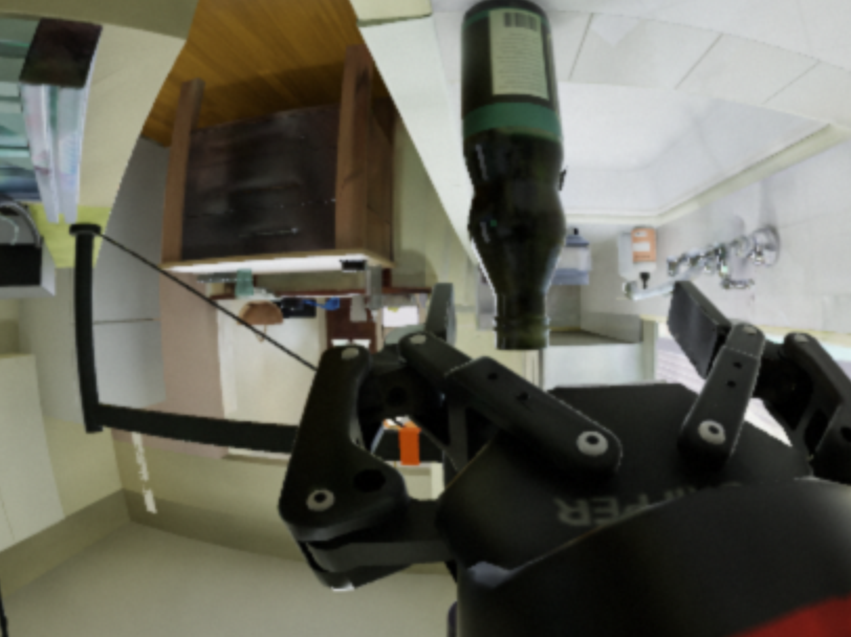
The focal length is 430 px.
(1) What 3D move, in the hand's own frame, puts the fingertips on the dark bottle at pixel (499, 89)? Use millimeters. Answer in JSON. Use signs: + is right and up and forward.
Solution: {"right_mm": -19, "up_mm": 79, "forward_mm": 115}
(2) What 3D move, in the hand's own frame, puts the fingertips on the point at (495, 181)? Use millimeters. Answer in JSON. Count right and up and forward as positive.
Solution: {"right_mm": -22, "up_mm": 24, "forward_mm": 96}
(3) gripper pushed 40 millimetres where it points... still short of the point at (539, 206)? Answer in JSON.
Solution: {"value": true}
